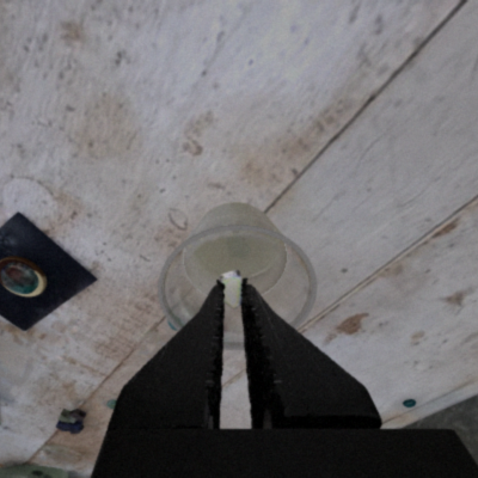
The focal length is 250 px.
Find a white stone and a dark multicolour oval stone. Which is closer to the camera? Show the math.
White stone: at (230, 294), depth ≈ 12.8 cm
Dark multicolour oval stone: at (24, 275), depth ≈ 20.8 cm
Compare the depths: 12.8 < 20.8
Closer to the camera: white stone
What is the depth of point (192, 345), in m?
0.072
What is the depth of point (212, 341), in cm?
7.5
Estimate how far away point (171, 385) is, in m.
0.057
